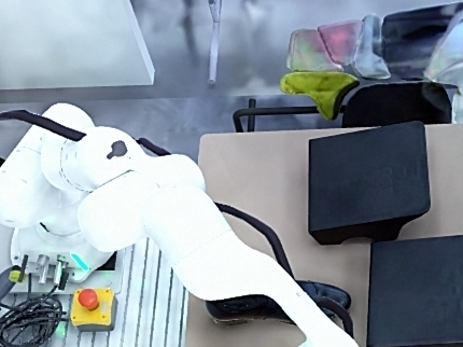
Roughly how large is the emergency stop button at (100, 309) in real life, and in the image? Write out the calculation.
Real span ≈ 9.1 cm
Opposite edges: (72, 309), (117, 309)
Span in pixels = 117 − 72 = 45 px
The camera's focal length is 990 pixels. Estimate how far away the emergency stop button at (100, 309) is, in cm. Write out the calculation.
Depth = focal length × real span / span in pixels = 990 × 9.1 / 45 = 200.2 cm
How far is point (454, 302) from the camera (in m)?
1.838
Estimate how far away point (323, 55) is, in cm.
281.2
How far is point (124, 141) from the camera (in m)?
1.595
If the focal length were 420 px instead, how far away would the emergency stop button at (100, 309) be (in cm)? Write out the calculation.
Depth = focal length × real span / span in pixels = 420 × 9.1 / 45 = 84.9 cm
